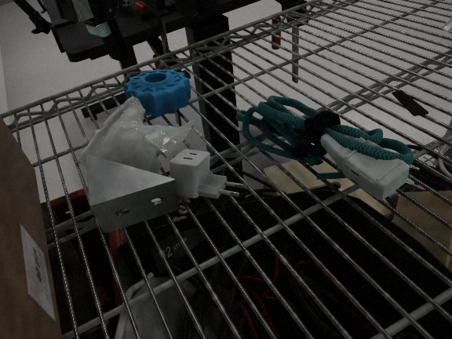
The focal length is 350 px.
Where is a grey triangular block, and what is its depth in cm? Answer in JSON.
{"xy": [108, 193], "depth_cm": 29.6}
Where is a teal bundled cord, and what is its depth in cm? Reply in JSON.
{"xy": [351, 146], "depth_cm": 26.9}
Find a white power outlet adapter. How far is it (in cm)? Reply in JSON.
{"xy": [185, 172], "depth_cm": 30.2}
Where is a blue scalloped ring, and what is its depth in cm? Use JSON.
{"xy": [158, 84], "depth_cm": 42.3}
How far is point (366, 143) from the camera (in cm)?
26.2
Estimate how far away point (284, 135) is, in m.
0.324
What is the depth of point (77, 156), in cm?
161.4
